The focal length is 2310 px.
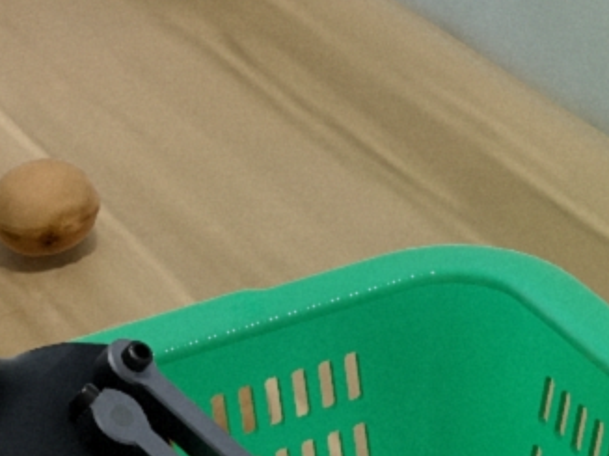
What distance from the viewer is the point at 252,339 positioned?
1.713 ft

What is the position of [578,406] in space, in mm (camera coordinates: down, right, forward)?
(40, 61, 511)

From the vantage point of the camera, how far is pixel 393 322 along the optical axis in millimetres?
537

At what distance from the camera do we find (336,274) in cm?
54.0

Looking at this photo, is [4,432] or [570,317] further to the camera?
[570,317]

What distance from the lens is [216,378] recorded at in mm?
520

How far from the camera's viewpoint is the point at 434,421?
54.7 cm

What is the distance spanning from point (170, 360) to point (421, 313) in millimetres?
63

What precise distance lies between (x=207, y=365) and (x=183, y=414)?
105 mm

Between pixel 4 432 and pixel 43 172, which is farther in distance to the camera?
pixel 43 172

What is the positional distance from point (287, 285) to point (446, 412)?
0.049 meters

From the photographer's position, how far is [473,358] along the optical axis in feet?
1.776

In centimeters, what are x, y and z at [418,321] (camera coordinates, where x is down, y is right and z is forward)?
(2.2, 2.7, 54.0)

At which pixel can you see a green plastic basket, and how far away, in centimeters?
(449, 455), 54.9 centimeters

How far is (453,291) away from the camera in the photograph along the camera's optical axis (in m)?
0.539

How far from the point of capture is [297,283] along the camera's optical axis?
537 mm

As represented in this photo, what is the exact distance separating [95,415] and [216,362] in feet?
0.391

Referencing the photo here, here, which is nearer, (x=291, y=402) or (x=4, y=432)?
(x=4, y=432)
